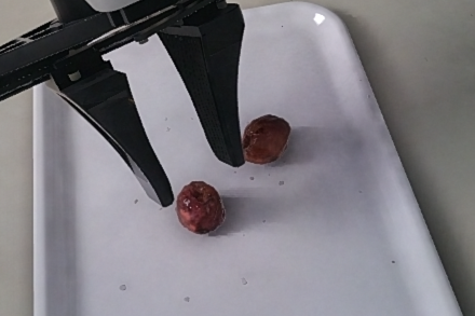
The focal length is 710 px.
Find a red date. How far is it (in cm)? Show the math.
Position in the image: (208, 207)
Opposite edges: (188, 184), (209, 231)
Span in pixels = √((209 - 188)² + (231 - 184)²) = 51 px
True span ≈ 2.6 cm
Depth = focal length × true span / span in pixels = 710 × 2.6 / 51 = 36.2 cm
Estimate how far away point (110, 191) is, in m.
0.390
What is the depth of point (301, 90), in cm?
42.2
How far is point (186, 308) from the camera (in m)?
0.343
